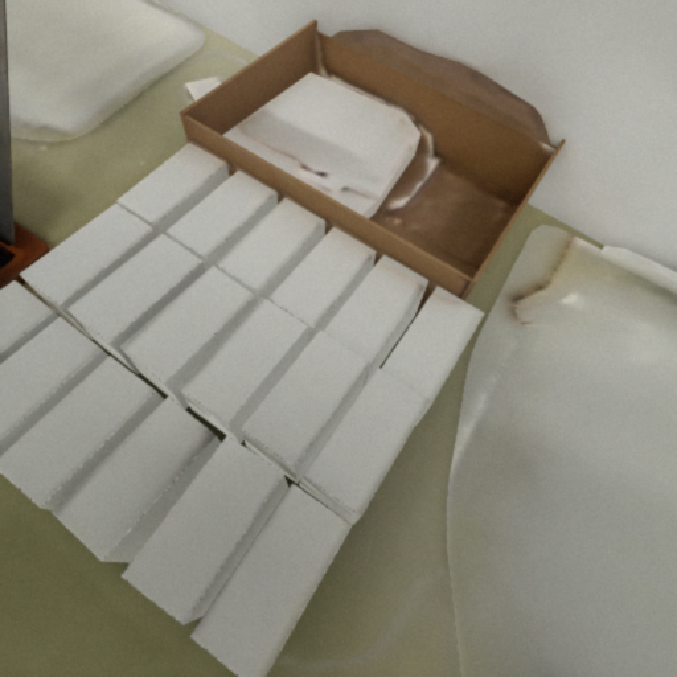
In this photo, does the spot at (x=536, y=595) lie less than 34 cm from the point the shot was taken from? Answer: Yes.
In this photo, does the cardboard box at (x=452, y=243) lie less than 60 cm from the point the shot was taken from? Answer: Yes.
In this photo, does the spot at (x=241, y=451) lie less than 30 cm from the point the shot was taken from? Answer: Yes.
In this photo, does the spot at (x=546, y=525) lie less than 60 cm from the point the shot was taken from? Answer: Yes.
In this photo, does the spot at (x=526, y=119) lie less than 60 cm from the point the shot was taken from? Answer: Yes.
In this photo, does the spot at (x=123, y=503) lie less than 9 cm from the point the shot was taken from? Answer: No.
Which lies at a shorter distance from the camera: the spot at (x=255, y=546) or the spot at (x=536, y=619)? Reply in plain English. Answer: The spot at (x=255, y=546), it seems.
